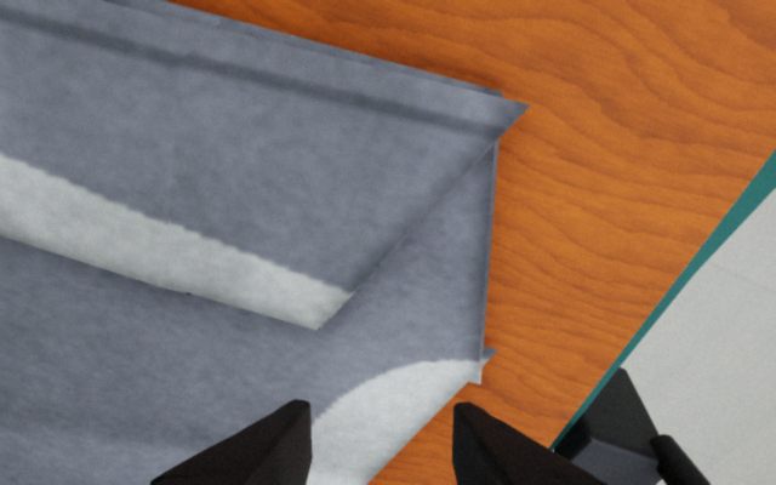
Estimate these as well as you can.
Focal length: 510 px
* **range to pixel 633,460 from gripper tips:** 23.2 centimetres
* **range to pixel 768,72 from gripper tips:** 9.9 centimetres
* **range to pixel 341,188 from gripper tips:** 4.9 centimetres
